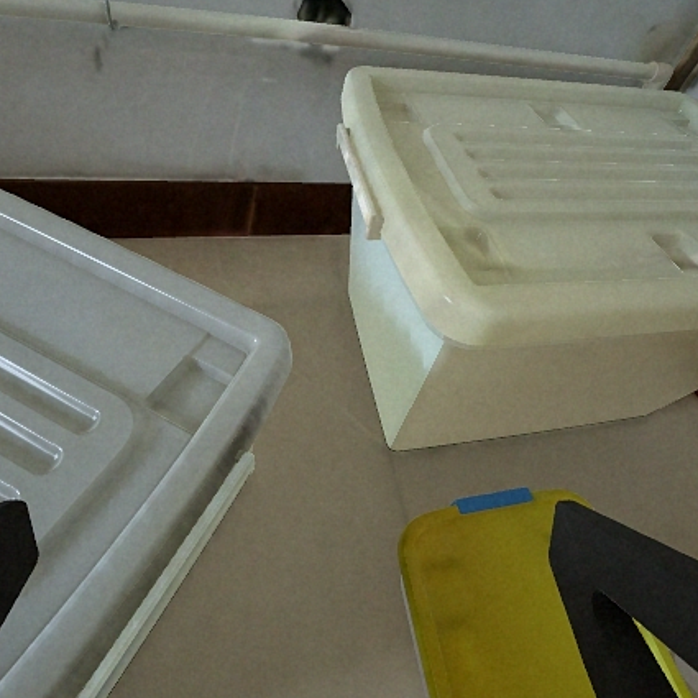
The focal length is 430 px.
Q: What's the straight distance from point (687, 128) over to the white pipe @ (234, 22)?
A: 686 mm
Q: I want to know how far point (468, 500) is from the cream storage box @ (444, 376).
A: 129 mm
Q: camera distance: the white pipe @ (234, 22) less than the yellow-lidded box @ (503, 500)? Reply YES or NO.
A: NO
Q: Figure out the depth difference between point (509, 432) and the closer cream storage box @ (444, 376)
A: 236 mm
